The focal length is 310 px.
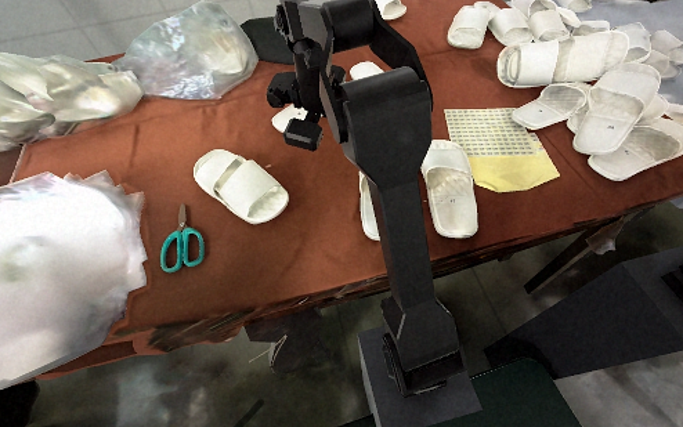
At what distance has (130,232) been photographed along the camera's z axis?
61.8 centimetres

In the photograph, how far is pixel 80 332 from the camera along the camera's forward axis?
0.497 metres

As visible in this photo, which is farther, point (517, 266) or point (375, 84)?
point (517, 266)

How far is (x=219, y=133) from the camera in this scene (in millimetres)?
782

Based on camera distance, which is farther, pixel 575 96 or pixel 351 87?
pixel 575 96

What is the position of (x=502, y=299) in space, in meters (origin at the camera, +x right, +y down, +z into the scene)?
(0.650, 0.347, 1.254)

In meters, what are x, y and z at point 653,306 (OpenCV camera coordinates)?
(0.489, 0.146, 0.487)

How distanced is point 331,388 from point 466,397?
812 millimetres

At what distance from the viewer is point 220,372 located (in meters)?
1.177

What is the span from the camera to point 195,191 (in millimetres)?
679

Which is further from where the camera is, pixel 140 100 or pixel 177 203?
pixel 140 100

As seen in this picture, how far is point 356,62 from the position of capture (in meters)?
0.914

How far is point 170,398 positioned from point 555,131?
4.832 ft

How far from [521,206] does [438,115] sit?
299mm

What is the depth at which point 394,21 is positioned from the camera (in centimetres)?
103.4

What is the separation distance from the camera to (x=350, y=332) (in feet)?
4.017

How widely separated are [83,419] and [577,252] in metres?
1.782
